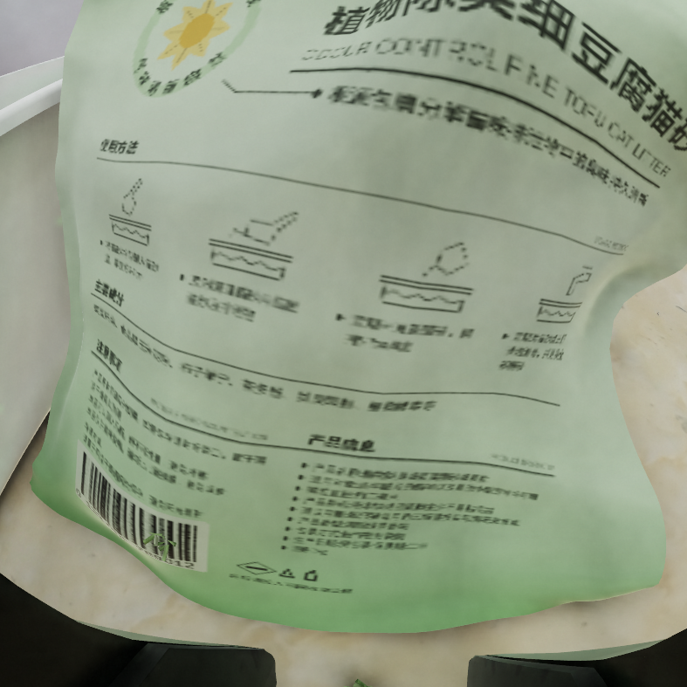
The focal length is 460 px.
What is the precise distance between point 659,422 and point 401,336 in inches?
6.80

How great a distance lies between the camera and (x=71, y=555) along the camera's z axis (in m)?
0.158

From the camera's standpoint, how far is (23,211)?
0.161 meters

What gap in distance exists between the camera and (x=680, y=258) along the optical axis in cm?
12.7

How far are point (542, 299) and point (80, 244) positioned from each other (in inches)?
5.83

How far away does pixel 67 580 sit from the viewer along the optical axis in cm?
15.0

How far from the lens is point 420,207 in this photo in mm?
89

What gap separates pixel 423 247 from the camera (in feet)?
0.311

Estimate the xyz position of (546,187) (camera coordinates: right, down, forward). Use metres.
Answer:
(0.044, -0.034, 0.089)

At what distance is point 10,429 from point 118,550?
0.079 meters

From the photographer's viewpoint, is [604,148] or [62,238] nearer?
[604,148]

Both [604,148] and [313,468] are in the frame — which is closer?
[604,148]

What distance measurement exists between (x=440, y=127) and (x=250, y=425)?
8.6cm

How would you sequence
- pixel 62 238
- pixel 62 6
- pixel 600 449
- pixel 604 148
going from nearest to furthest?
pixel 604 148, pixel 600 449, pixel 62 238, pixel 62 6

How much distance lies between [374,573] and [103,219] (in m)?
0.141

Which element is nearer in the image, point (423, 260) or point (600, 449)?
point (423, 260)

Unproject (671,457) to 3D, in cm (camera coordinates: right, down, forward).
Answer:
(15.6, 5.7, 17.5)

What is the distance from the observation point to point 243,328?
109 millimetres

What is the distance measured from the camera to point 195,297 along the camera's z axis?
0.111 metres

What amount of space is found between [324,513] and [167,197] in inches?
3.89

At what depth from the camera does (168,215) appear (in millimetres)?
104

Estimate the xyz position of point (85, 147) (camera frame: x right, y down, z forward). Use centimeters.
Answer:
(-8.3, -6.1, 12.1)

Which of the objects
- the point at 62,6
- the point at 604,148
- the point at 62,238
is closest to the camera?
the point at 604,148
